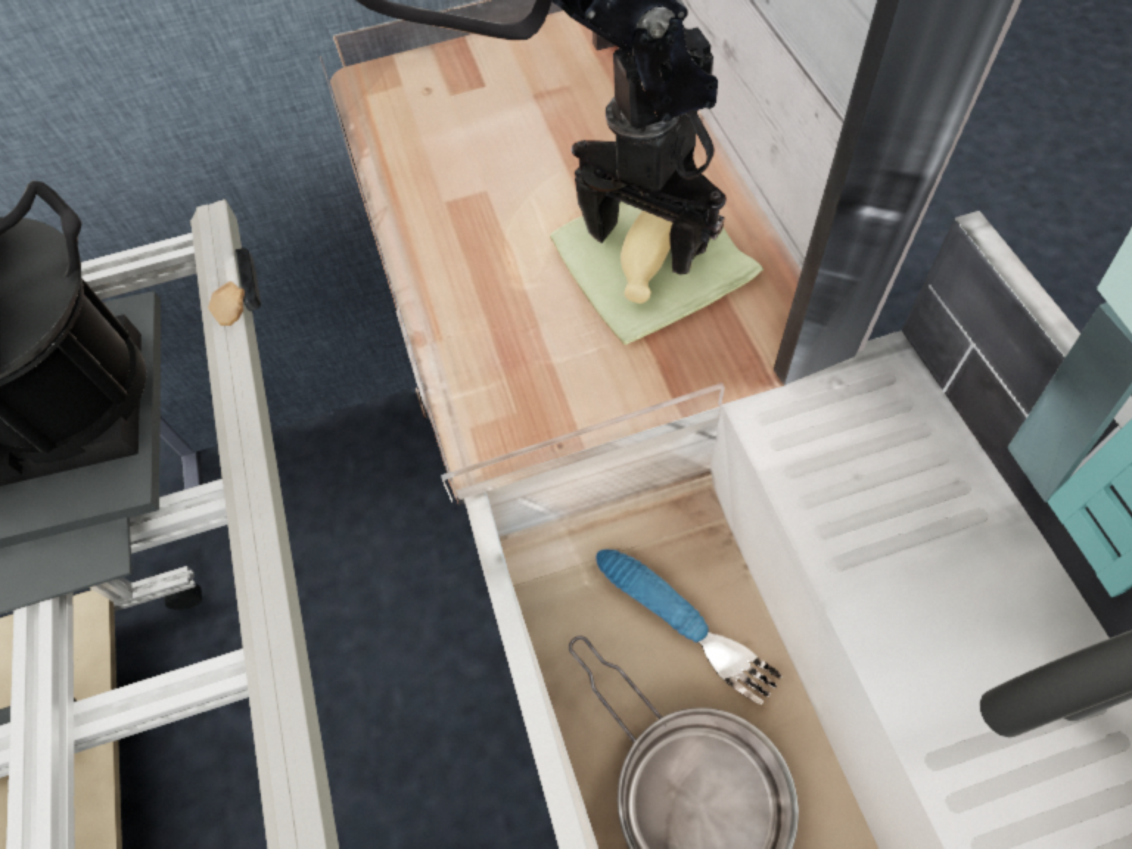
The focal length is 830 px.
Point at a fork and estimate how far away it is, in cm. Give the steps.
Location: (627, 574)
Edge pixels: (597, 553), (746, 672)
Size in the image = √((746 - 597)² + (672 - 553)²) = 191 px
Physical size ≈ 11.8 cm
Distance = focal length × physical size / size in the image = 830 × 11.8 / 191 = 51.3 cm
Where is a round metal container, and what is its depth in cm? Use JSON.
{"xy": [692, 776], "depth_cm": 48.6}
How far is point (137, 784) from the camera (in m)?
0.934
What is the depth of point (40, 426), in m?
0.425
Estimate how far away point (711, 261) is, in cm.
54.2
